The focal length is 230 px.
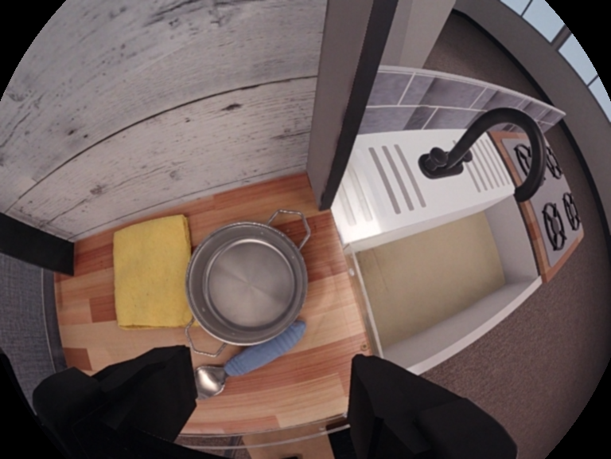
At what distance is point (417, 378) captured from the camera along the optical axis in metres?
0.041

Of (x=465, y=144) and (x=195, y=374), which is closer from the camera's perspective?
(x=195, y=374)

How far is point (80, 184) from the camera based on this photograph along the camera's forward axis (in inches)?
4.70

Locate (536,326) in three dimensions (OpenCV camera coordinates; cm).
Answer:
(124.9, 52.2, 69.4)

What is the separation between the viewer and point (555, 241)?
0.225 metres

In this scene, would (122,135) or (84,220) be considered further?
(84,220)

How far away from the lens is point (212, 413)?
15.9 centimetres

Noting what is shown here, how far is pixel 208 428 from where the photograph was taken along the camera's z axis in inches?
6.01

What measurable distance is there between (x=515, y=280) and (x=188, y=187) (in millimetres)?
512

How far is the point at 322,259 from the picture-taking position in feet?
0.685

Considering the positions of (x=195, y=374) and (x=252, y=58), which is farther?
(x=195, y=374)

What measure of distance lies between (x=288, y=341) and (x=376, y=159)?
20.8cm

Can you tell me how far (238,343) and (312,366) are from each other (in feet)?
0.238

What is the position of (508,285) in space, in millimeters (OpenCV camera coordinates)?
(363, 100, 284)

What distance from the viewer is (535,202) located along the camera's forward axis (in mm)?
249

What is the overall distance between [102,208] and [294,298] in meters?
0.210

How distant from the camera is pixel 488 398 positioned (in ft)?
1.953

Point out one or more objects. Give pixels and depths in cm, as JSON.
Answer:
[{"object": "silver metal pot", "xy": [232, 264], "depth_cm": 20.2}]
